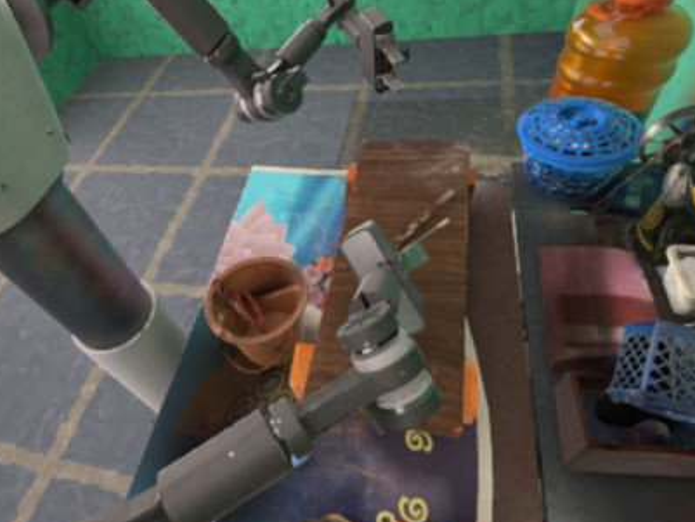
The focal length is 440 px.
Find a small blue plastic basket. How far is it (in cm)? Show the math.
Position in the image: (661, 399)
Endpoints: (672, 419), (694, 328)
Apparent size = √((694 − 672)² + (419 − 328)²) = 94 px
Real size ≈ 12.5 cm
Distance from the camera = focal length × real size ÷ apparent size = 440 × 12.5 ÷ 94 = 58.5 cm
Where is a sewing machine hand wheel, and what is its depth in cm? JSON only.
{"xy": [676, 150], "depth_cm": 74.2}
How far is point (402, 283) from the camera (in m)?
0.532
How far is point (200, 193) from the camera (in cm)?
238.5
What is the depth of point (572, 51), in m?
1.111
